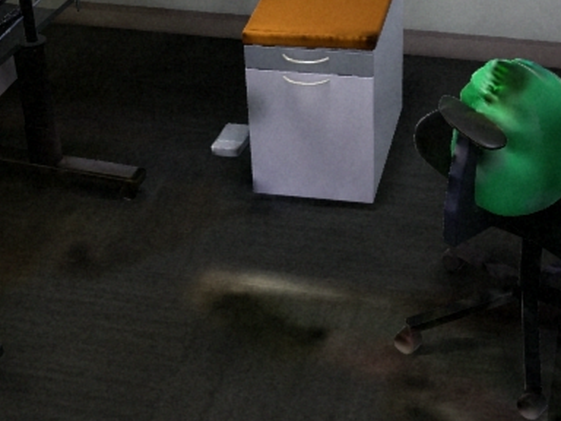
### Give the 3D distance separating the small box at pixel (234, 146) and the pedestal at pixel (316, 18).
Approximately 0.59 metres.

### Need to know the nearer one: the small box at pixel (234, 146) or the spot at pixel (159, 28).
The small box at pixel (234, 146).

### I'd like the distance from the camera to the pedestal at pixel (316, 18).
Approximately 3.36 metres.

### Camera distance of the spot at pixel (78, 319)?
Approximately 3.19 metres.

